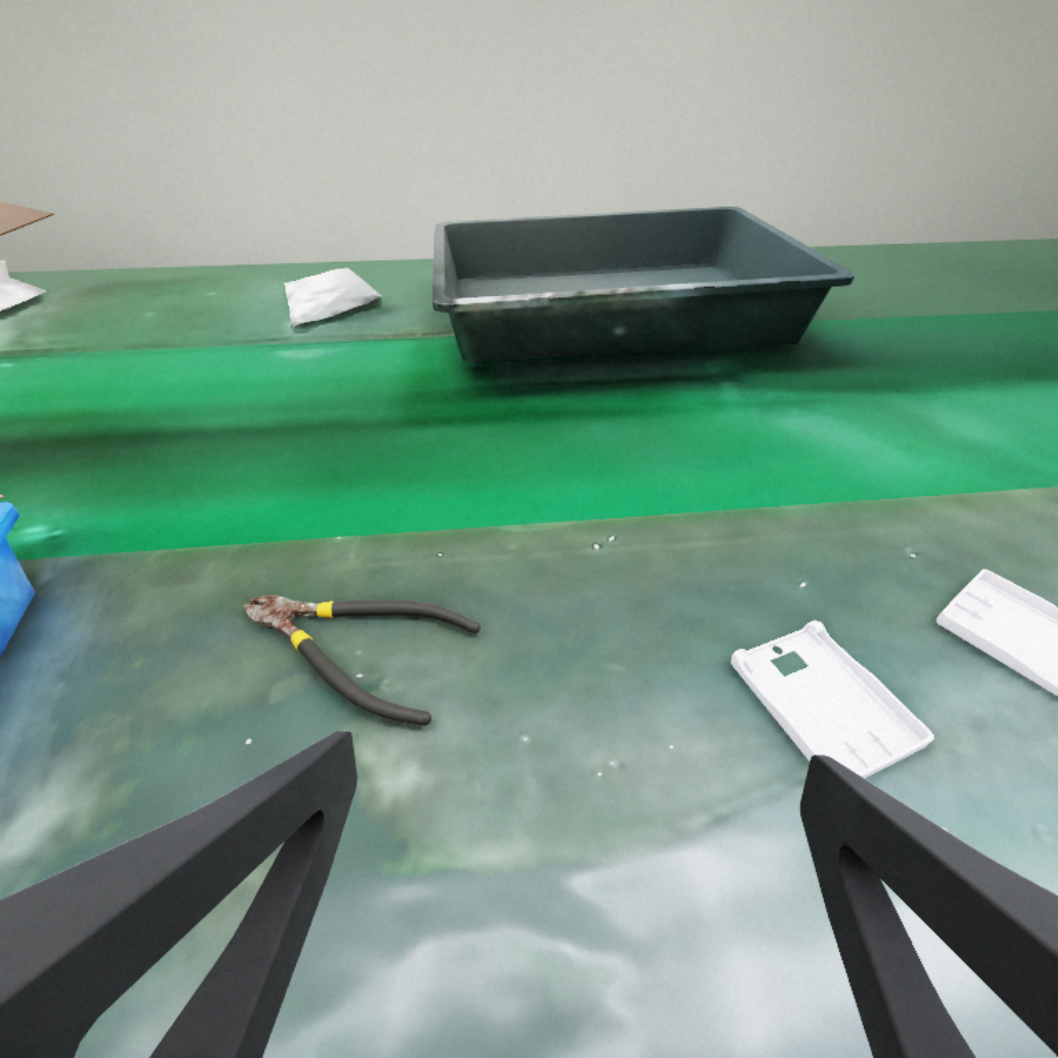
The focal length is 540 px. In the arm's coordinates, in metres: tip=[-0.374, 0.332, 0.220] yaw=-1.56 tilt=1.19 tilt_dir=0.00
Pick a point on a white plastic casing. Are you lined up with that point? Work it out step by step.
White plastic casing: pixel (857, 737)
Where the gripper would land, going straight down: (548, 962)
Offset right in the picture ≈ 0.164 m
Offset up in the picture ≈ 0.113 m
Picture right, in the arm's axes = (cos(yaw), sin(yaw)) = (cos(-1.56), sin(-1.56)) = (0.011, -1.000)
Picture up, in the arm's axes = (-sin(yaw), cos(yaw)) = (1.000, 0.011)
Move = offset right * picture right + offset up * picture up = 0.164 * (0.011, -1.000) + 0.113 * (1.000, 0.011) = (0.115, -0.163) m
Goal = tip + move = (-0.374, 0.332) + (0.115, -0.163) = (-0.259, 0.169) m
Length of the move = sqrt(0.115^2 + (-0.163)^2) = 0.199 m
Lined up (within 0.02 m)? 0.199 >= 0.02, so no
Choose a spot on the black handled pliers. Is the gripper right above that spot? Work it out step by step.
Black handled pliers: pixel (283, 615)
Where the gripper would land, going straight down: (548, 962)
Offset right in the picture ≈ -0.183 m
Offset up in the picture ≈ 0.164 m
Picture right, in the arm's axes = (cos(yaw), sin(yaw)) = (cos(-1.56), sin(-1.56)) = (0.011, -1.000)
Picture up, in the arm's axes = (-sin(yaw), cos(yaw)) = (1.000, 0.011)
Move = offset right * picture right + offset up * picture up = -0.183 * (0.011, -1.000) + 0.164 * (1.000, 0.011) = (0.162, 0.185) m
Goal = tip + move = (-0.374, 0.332) + (0.162, 0.185) = (-0.212, 0.517) m
Length of the move = sqrt(0.162^2 + 0.185^2) = 0.246 m
Lined up (within 0.02 m)? 0.246 >= 0.02, so no
